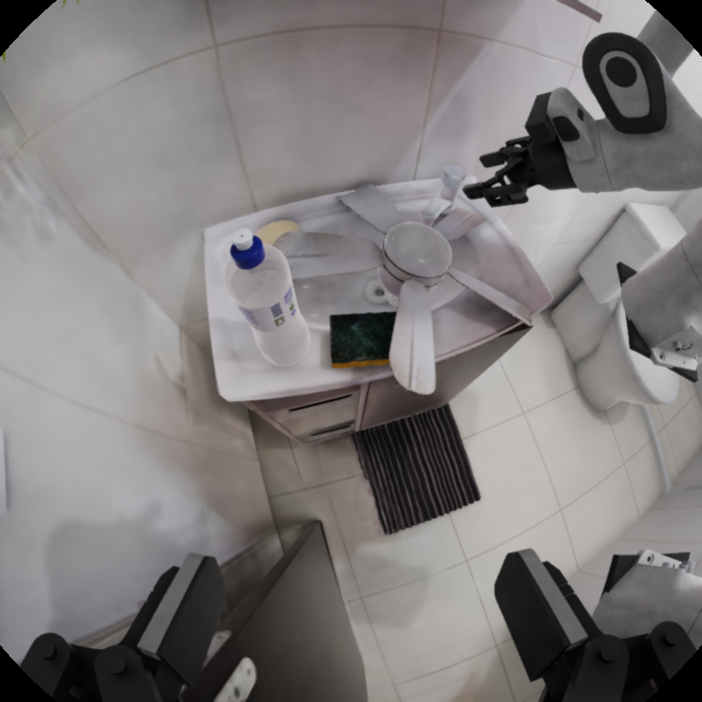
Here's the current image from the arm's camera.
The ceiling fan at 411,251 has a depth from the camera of 36.4 centimeters.
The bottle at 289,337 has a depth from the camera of 32.9 centimeters.
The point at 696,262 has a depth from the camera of 21.8 centimeters.
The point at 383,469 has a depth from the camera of 108.4 centimeters.
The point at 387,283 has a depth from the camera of 41.6 centimeters.
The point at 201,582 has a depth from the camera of 6.1 centimeters.
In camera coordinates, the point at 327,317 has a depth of 47.6 centimeters.
